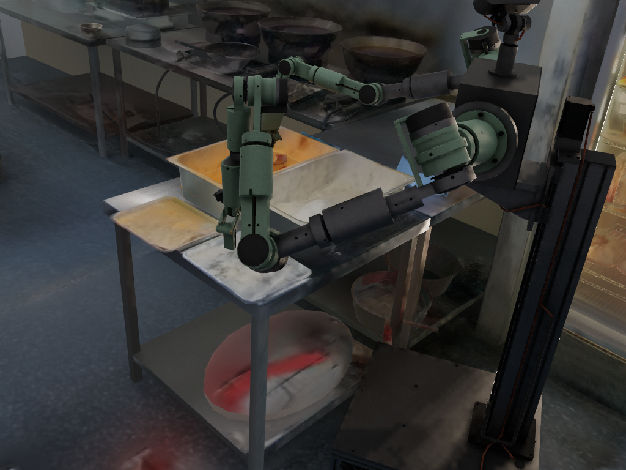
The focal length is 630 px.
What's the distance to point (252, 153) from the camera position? about 115 cm
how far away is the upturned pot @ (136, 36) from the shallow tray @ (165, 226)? about 229 cm
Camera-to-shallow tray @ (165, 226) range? about 198 cm
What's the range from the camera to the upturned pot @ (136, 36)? about 384 cm
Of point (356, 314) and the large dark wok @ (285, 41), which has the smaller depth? point (356, 314)
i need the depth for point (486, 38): about 176 cm
